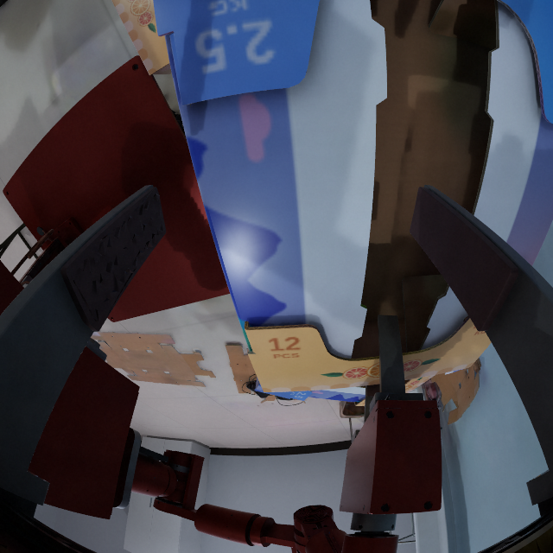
<question>Tell me how far into the scene the flat cardboard sheet near (139, 358) sits, measured from the camera.
[a] 1468 mm
[b] 793 mm
[c] 2715 mm
[d] 429 mm</question>
<answer>a</answer>
<question>the depth at the point at (255, 333)?
[a] 296 mm
[b] 671 mm
[c] 446 mm
[d] 197 mm</question>
<answer>d</answer>
<question>Next: the point at (301, 26) or the point at (85, 204), which is closer to the camera?
[a] the point at (85, 204)
[b] the point at (301, 26)</question>
<answer>b</answer>
<question>how much deeper in the frame is the point at (376, 240) than the point at (421, 203)
[a] 167 mm
[b] 50 mm
[c] 91 mm</question>
<answer>a</answer>
<question>Verify: the point at (333, 346) has smaller depth from the camera than the point at (414, 304).
[a] No
[b] Yes</question>
<answer>b</answer>
<question>How long would a straight line from the flat cardboard sheet near (139, 358) to the point at (376, 240) be?
[a] 493 mm
[b] 1623 mm
[c] 1091 mm
[d] 733 mm</question>
<answer>b</answer>
<question>Length of the straight line joining the point at (85, 204) and the point at (414, 304)?
[a] 660 mm
[b] 236 mm
[c] 1106 mm
[d] 394 mm</question>
<answer>a</answer>
